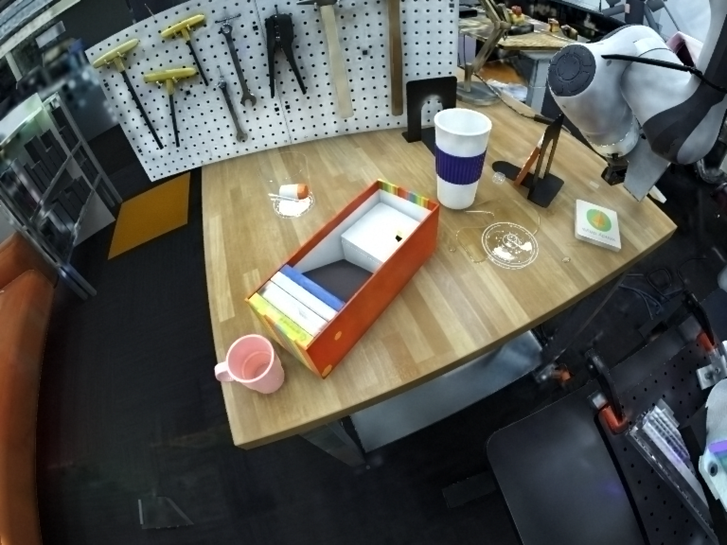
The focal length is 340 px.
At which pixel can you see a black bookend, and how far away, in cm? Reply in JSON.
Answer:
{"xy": [548, 190], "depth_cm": 58.6}

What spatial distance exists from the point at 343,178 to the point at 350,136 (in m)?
0.17

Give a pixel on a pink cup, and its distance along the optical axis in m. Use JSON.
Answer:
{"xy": [257, 372], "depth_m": 0.393}

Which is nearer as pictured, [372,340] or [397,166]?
[372,340]

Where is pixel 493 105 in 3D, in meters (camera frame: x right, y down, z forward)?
(0.367, -0.471, 0.826)

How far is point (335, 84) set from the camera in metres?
0.61

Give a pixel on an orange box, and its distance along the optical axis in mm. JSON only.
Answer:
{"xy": [368, 310], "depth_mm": 423}

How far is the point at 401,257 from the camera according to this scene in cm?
43.0

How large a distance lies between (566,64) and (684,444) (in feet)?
1.54

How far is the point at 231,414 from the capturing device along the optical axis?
1.285 ft

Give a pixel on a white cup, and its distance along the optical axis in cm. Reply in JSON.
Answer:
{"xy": [459, 125], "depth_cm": 51.4}

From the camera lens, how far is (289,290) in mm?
390

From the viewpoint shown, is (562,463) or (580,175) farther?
(580,175)

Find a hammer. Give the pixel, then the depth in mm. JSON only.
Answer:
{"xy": [334, 46], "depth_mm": 554}

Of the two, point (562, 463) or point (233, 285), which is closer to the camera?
point (562, 463)

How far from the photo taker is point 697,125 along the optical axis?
18.9cm

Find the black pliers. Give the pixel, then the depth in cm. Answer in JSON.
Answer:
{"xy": [286, 28], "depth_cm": 53.0}

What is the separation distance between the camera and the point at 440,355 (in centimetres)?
41.8

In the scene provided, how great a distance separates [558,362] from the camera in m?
1.07

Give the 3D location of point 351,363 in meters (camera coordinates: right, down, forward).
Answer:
(-0.015, 0.117, 0.424)

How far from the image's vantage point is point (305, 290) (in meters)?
0.39

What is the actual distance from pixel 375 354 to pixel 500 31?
86.3 cm

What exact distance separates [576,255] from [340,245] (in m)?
0.39
